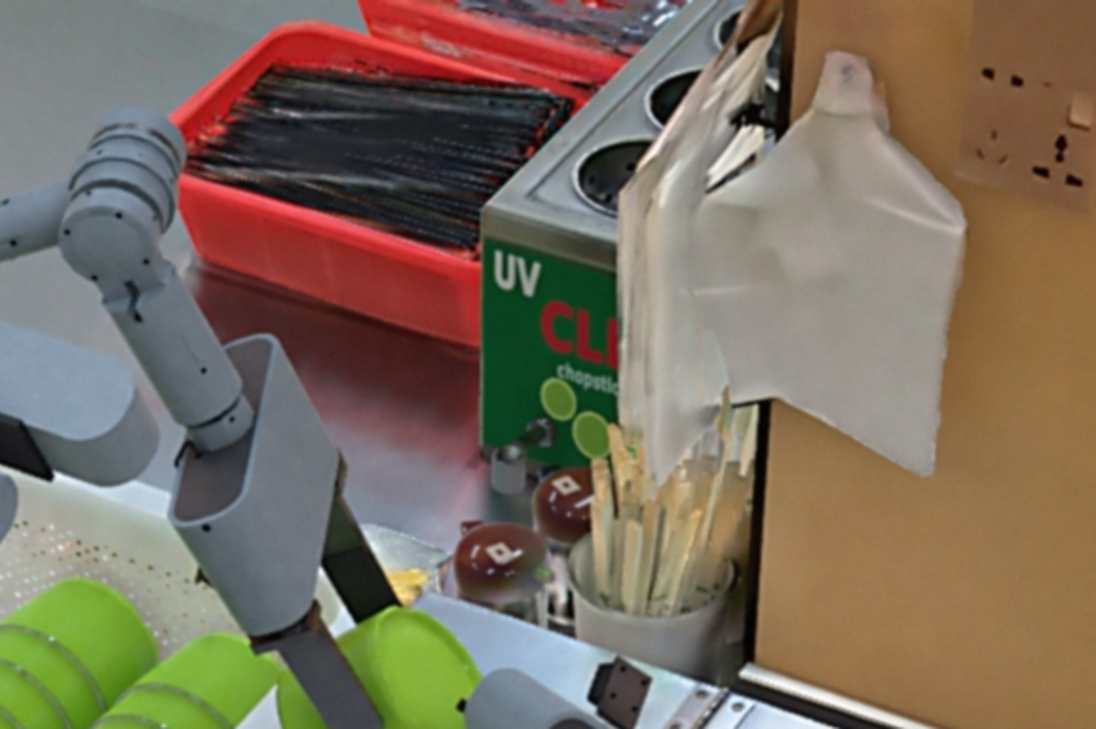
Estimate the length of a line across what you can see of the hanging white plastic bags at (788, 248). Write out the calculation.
True size ~ 16.5 cm
Opposite edges: (689, 233), (962, 276)
Apparent size = sqrt((962 - 689)**2 + (276 - 233)**2) = 276 px
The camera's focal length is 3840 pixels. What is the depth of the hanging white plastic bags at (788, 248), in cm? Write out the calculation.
Depth = focal length * true size / apparent size = 3840 * 16.5 / 276 = 229.6 cm
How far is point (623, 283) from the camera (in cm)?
229.8
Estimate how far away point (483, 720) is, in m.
2.031
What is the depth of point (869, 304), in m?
2.206
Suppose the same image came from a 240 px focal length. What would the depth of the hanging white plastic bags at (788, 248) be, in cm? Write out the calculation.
Depth = focal length * true size / apparent size = 240 * 16.5 / 276 = 14.3 cm
